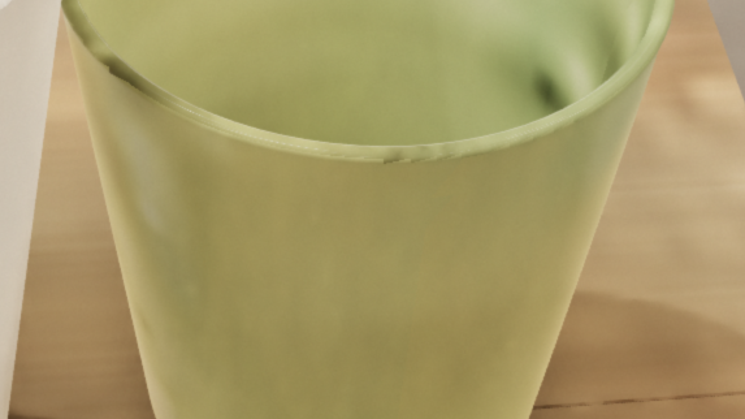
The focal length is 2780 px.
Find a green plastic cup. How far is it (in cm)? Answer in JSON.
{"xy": [302, 51], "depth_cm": 39.7}
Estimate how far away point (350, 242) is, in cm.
33.1
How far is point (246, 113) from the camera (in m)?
0.398
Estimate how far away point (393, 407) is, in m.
0.357
